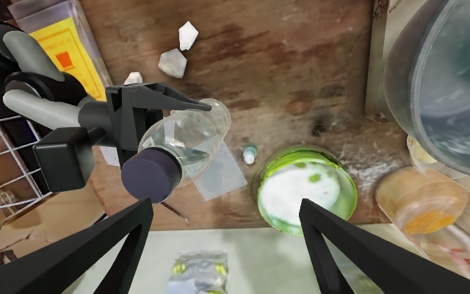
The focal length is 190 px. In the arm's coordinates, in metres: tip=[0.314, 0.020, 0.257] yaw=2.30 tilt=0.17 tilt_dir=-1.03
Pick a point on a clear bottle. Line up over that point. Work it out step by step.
Clear bottle: at (203, 133)
Where the gripper would land: (251, 115)
Error right in the picture: about -0.034 m
Error up in the picture: about 0.022 m (measured parallel to the ground, though from here the point appears below the landing spot)
Picture right, in the arm's axes = (cos(yaw), sin(yaw)) = (cos(2.30), sin(2.30)) = (-0.666, 0.746)
Picture up, in the arm's axes = (-sin(yaw), cos(yaw)) = (-0.746, -0.666)
Move = error right * picture right + error up * picture up = -0.034 * (-0.666, 0.746) + 0.022 * (-0.746, -0.666) = (0.006, -0.040) m
Goal = tip + move = (0.314, 0.020) + (0.006, -0.040) = (0.320, -0.020) m
Distance to move = sqrt(0.006^2 + (-0.040)^2) = 0.040 m
Lined up already (within 0.02 m)? 0.040 >= 0.02, so no
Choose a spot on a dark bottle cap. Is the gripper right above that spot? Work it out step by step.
Dark bottle cap: at (161, 170)
Where the gripper would land: (251, 115)
Error right in the picture: about -0.046 m
Error up in the picture: about 0.013 m (measured parallel to the ground, though from here the point appears below the landing spot)
Picture right, in the arm's axes = (cos(yaw), sin(yaw)) = (cos(2.30), sin(2.30)) = (-0.666, 0.746)
Picture up, in the arm's axes = (-sin(yaw), cos(yaw)) = (-0.746, -0.666)
Move = error right * picture right + error up * picture up = -0.046 * (-0.666, 0.746) + 0.013 * (-0.746, -0.666) = (0.021, -0.043) m
Goal = tip + move = (0.314, 0.020) + (0.021, -0.043) = (0.335, -0.023) m
Distance to move = sqrt(0.021^2 + (-0.043)^2) = 0.048 m
Lined up (within 0.02 m)? 0.048 >= 0.02, so no
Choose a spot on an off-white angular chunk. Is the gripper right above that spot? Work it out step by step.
Off-white angular chunk: at (174, 67)
Where the gripper would land: (251, 115)
Error right in the picture: about -0.129 m
Error up in the picture: about 0.075 m
Picture right, in the arm's axes = (cos(yaw), sin(yaw)) = (cos(2.30), sin(2.30)) = (-0.666, 0.746)
Picture up, in the arm's axes = (-sin(yaw), cos(yaw)) = (-0.746, -0.666)
Move = error right * picture right + error up * picture up = -0.129 * (-0.666, 0.746) + 0.075 * (-0.746, -0.666) = (0.030, -0.146) m
Goal = tip + move = (0.314, 0.020) + (0.030, -0.146) = (0.344, -0.126) m
Distance to move = sqrt(0.030^2 + (-0.146)^2) = 0.149 m
Lined up (within 0.02 m)? 0.149 >= 0.02, so no
